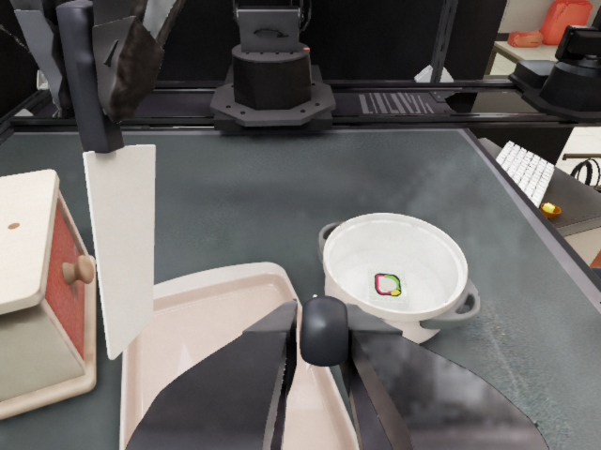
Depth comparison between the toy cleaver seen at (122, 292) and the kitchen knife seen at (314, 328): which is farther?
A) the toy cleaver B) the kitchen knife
A

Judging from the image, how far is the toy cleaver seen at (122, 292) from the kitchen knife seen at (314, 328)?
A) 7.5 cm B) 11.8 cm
B

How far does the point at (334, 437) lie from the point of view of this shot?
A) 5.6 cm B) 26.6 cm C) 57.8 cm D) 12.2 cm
B

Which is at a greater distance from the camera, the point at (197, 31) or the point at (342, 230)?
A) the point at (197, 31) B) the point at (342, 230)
A

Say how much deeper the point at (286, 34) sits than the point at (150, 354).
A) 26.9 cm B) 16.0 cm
A

